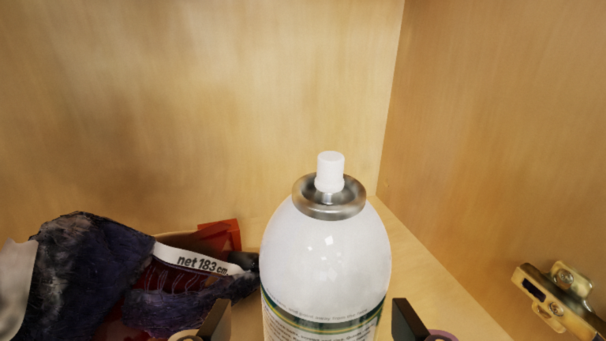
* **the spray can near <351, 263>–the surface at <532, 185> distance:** 0.187 m.
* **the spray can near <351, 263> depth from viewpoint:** 0.126 m.
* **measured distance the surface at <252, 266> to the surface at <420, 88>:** 0.250 m.
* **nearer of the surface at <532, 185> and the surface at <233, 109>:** The surface at <532, 185>.
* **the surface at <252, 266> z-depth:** 0.299 m.
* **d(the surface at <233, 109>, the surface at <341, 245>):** 0.247 m.
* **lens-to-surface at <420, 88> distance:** 0.336 m.
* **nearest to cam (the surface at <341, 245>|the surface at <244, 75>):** The surface at <341, 245>.
